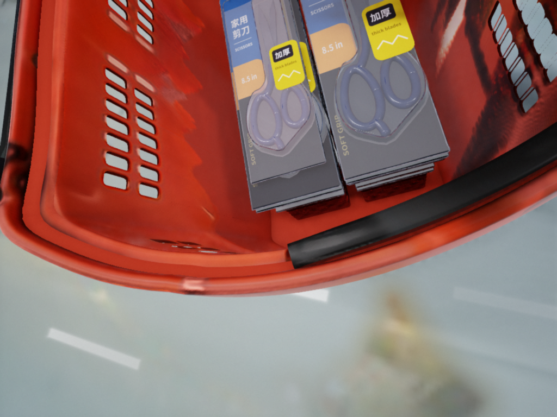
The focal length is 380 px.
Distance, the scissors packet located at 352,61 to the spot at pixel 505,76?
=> 143 mm
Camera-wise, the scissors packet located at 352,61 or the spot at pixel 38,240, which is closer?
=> The spot at pixel 38,240
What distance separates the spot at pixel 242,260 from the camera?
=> 189 mm
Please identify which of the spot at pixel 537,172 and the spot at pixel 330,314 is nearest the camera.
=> The spot at pixel 537,172
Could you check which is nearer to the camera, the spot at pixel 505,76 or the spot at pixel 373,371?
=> The spot at pixel 505,76
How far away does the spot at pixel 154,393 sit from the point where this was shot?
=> 589 mm
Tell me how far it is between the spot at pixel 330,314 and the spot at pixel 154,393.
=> 306 mm
